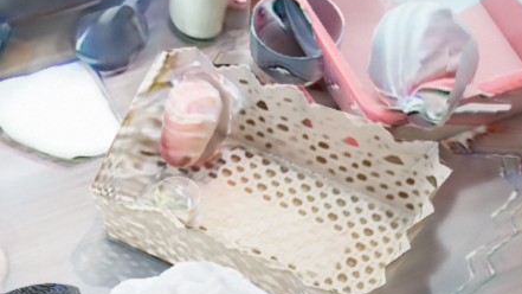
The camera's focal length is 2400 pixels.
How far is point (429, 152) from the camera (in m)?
2.266
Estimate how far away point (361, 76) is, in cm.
240.5
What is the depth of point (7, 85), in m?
2.332
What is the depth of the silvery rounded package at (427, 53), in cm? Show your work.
True span ≈ 11.4 cm
Opposite edges: (384, 102), (460, 16)
Span in the image = √((460 − 384)² + (102 − 16)²) = 115 px
Distance = focal length × true span / span in the image = 2400 × 11.4 / 115 = 237.9 cm
